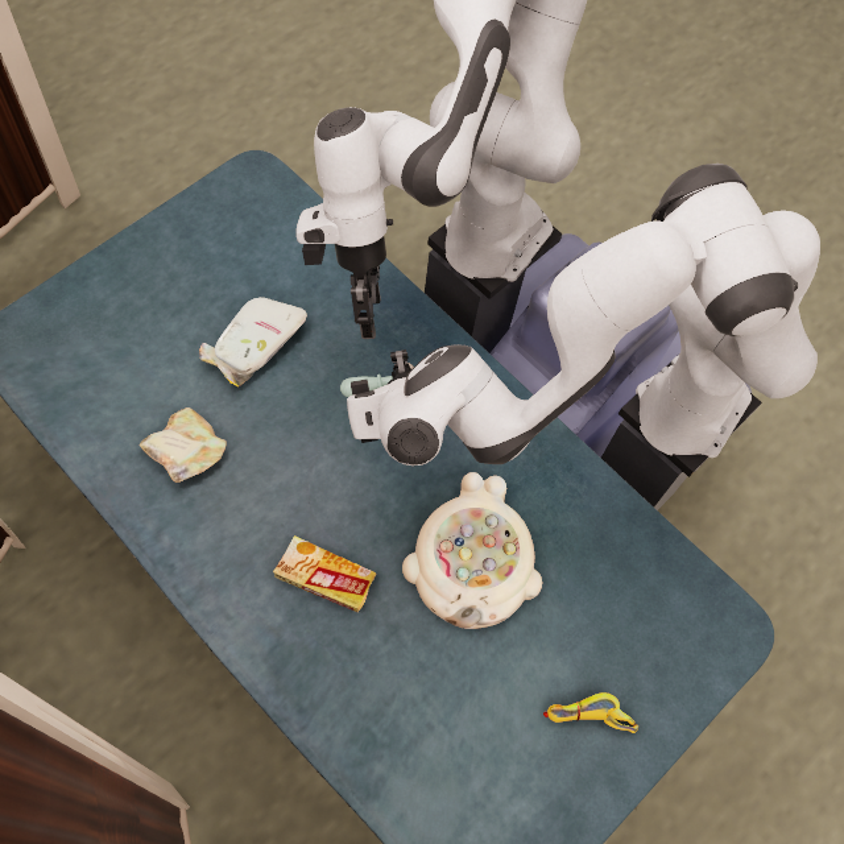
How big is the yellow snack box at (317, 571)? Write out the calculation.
Real span ≈ 15.2 cm
Edges: (283, 556), (367, 593)
Apparent span = √((367 − 283)² + (593 − 556)²) = 92 px
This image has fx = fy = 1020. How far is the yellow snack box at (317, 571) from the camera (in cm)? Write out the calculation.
Distance from the camera = focal length × real span / apparent span = 1020 × 15.2 / 92 = 168.5 cm
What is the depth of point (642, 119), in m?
3.108
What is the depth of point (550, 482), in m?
1.795
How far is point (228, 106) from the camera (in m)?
3.024
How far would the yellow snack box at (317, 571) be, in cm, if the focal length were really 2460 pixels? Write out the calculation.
Distance from the camera = focal length × real span / apparent span = 2460 × 15.2 / 92 = 406.4 cm
